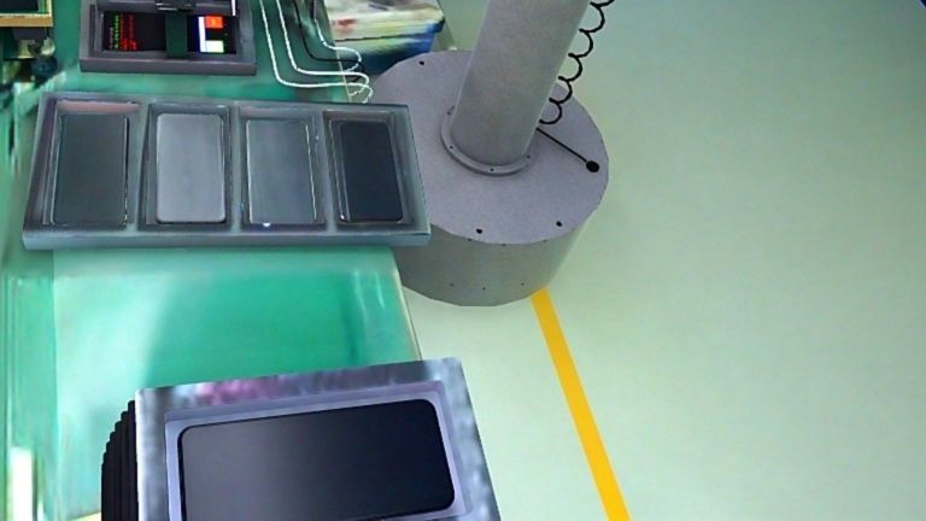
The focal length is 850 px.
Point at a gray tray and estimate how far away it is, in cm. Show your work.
Location: (142, 126)
Edges: (30, 170), (419, 170)
Apparent size = 419 - 30 = 389 px
True size ≈ 42.5 cm
Distance from the camera = focal length * true size / apparent size = 850 * 42.5 / 389 = 92.9 cm
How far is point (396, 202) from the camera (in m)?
1.001
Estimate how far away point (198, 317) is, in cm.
87.3
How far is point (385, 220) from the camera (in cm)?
98.3
